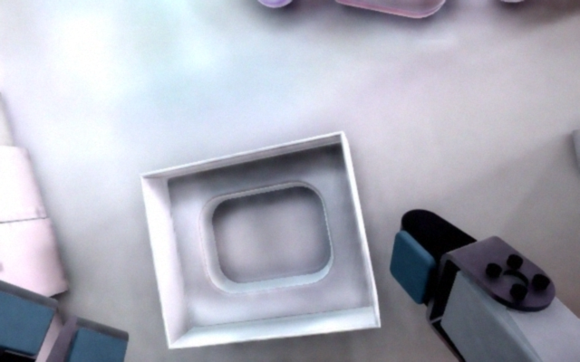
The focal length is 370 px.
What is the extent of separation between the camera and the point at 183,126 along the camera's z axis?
0.708 feet

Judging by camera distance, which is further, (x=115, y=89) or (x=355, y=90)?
(x=115, y=89)

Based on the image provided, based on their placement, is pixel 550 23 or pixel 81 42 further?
pixel 81 42

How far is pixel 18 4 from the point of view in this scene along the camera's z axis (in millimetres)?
239

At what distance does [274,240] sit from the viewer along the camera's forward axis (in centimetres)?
19.3

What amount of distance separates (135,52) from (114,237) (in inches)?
4.43

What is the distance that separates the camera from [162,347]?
218 millimetres

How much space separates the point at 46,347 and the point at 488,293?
0.238 meters

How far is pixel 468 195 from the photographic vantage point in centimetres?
18.5

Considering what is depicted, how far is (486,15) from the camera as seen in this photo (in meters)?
0.183

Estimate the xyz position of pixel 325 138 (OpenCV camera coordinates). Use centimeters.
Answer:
(1.5, -1.8, 15.5)

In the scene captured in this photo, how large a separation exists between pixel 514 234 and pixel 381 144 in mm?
78

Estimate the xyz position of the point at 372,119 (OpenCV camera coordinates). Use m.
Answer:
(0.044, -0.032, 0.194)

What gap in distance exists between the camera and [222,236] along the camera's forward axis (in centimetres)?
19.9

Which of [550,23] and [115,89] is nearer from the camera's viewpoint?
[550,23]

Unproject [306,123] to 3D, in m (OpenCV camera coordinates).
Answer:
(0.009, -0.031, 0.201)

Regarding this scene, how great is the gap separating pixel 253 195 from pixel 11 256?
13.7 cm

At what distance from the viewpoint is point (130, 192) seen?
0.730 feet

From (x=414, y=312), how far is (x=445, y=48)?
0.136 meters

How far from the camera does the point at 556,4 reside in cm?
17.7

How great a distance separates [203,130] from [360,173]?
9.3 centimetres
